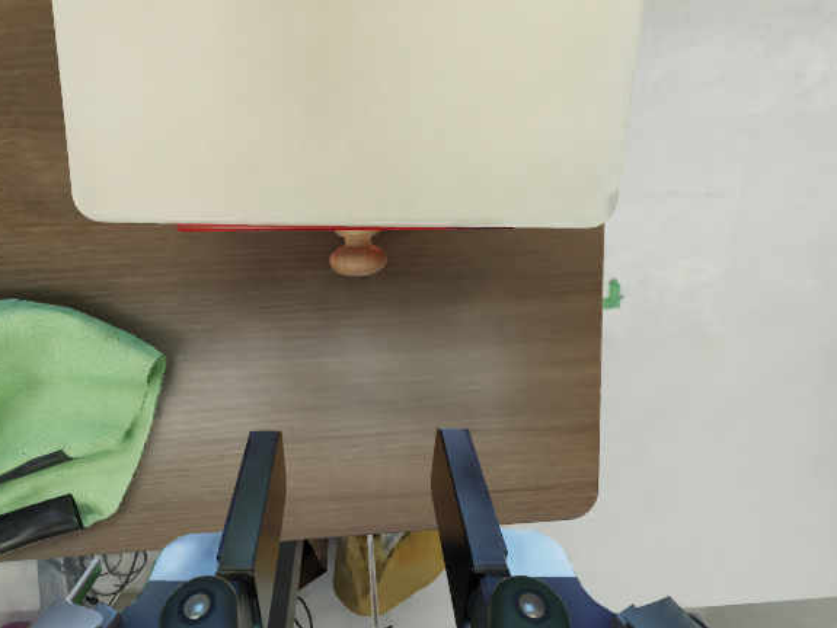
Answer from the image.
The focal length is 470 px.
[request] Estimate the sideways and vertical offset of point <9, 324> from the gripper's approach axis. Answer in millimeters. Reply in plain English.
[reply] Go 163 mm left and 19 mm down.
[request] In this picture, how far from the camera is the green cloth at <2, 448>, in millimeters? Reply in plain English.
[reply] 245 mm or so.
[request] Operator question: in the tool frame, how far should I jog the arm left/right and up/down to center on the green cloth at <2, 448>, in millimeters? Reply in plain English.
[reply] Move 185 mm left and 88 mm down.
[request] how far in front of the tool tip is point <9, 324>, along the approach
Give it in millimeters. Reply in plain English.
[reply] It's 103 mm.
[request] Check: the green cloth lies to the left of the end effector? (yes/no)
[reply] Yes.
